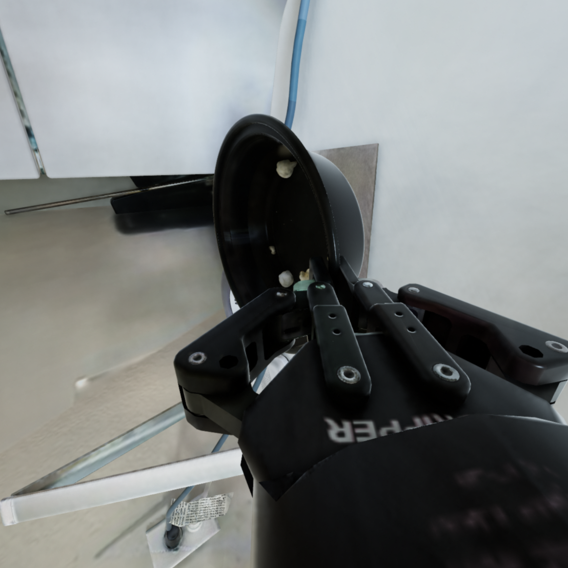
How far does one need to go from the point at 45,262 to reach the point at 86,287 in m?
0.260

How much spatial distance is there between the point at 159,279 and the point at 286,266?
0.963 metres

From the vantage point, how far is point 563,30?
143 mm

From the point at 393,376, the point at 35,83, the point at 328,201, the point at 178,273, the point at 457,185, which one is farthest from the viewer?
the point at 178,273

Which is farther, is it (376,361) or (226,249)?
(226,249)

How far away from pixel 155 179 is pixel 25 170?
100.7 cm

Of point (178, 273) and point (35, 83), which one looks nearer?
point (35, 83)

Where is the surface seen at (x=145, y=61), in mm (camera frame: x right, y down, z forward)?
(-352, -568, 683)

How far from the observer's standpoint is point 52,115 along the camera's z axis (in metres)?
0.642

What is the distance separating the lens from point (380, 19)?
8.39 inches

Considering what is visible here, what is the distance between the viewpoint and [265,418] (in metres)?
0.071

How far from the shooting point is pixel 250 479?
0.238ft

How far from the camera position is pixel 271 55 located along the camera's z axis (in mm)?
844

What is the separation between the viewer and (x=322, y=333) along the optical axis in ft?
0.298

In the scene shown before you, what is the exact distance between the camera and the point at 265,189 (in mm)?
274

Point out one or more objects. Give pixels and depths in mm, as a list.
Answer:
- white folding fixture (49,497): 340 mm

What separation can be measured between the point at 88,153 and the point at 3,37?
0.797ft

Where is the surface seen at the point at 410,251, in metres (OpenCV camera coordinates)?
(0.109, -0.029, 0.243)
